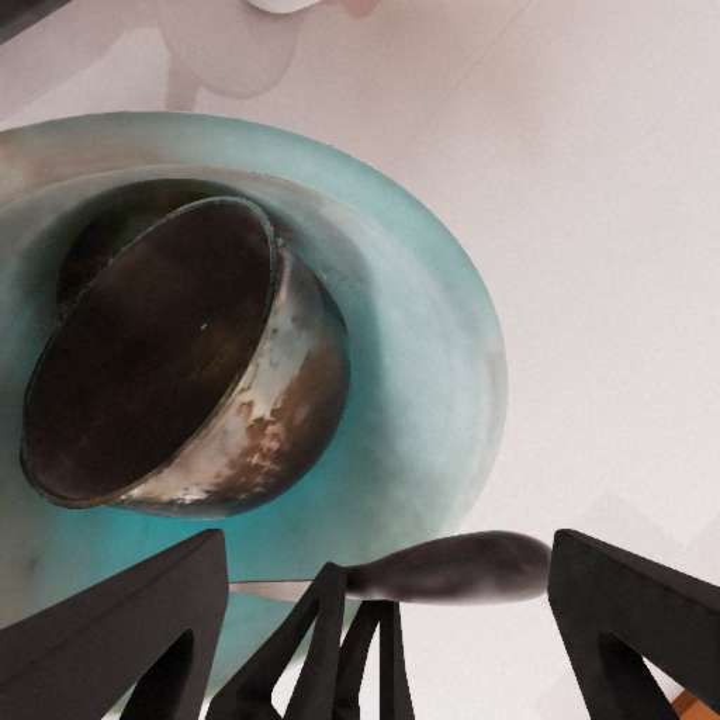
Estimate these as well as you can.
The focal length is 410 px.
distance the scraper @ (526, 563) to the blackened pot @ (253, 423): 18 cm.
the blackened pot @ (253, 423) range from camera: 26 cm.
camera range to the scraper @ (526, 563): 12 cm.
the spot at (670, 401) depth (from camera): 98 cm.
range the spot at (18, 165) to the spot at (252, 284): 33 cm.
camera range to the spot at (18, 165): 13 cm.
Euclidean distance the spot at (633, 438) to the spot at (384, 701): 104 cm.
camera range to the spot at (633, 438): 99 cm.
